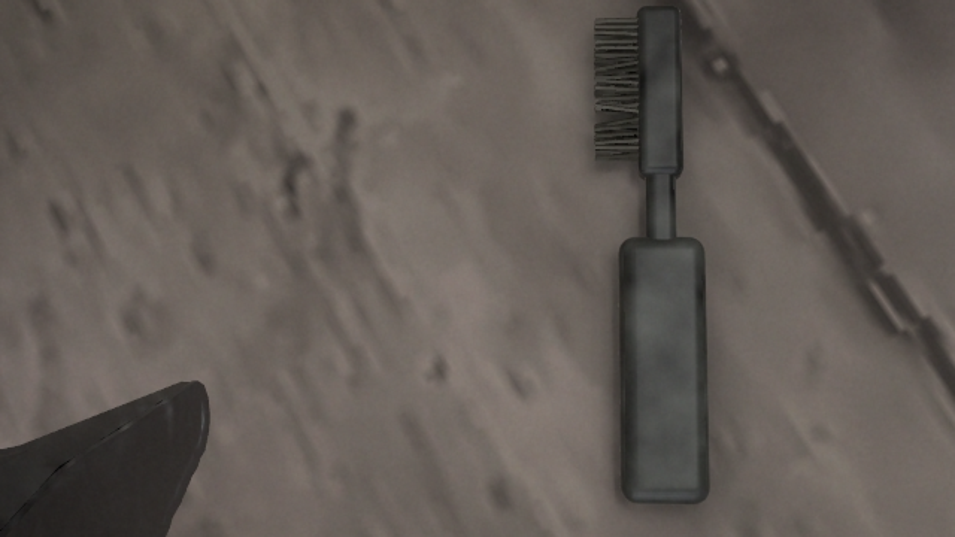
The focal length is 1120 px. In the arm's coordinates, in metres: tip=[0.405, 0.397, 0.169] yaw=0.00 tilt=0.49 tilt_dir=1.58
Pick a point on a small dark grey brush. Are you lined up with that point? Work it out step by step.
Small dark grey brush: at (654, 330)
Going straight down, the gripper lands at: (624, 412)
Gap right in the image ~ 0.006 m
Gap up in the image ~ 0.016 m
Image right, in the arm's axes = (cos(yaw), sin(yaw)) = (cos(0.00), sin(0.00)) = (1.000, 0.000)
Image up, in the arm's axes = (-sin(yaw), cos(yaw)) = (0.000, 1.000)
Move = gap right * image right + gap up * image up = 0.006 * (1.000, 0.000) + 0.016 * (0.000, 1.000) = (0.006, 0.016) m
New position = tip + move = (0.405, 0.397) + (0.006, 0.016) = (0.411, 0.413) m
Distance to move = sqrt(0.006**2 + 0.016**2) = 0.017 m
Lined up (within 0.02 m)? 0.017 < 0.02, so yes
